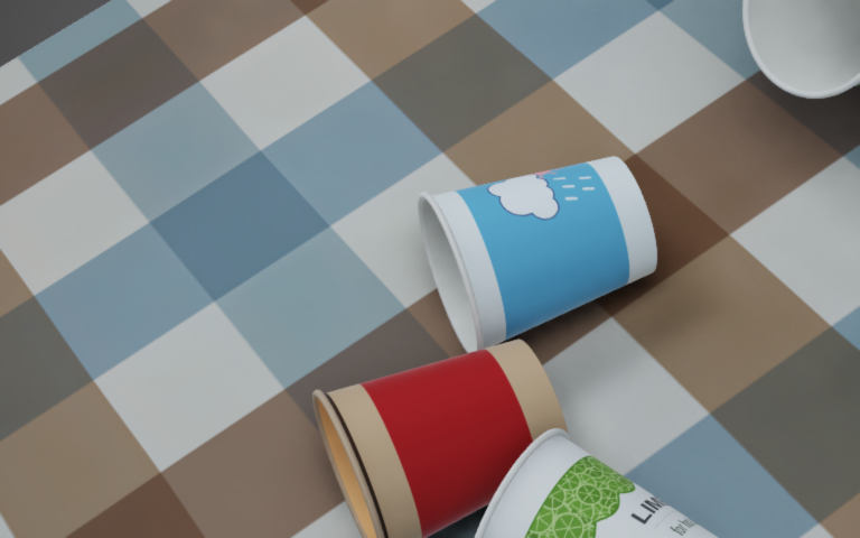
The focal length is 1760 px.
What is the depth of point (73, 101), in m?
0.888
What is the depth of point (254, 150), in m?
0.839
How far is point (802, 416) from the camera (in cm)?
68.4
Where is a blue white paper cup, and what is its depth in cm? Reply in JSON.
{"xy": [554, 266], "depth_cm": 69.7}
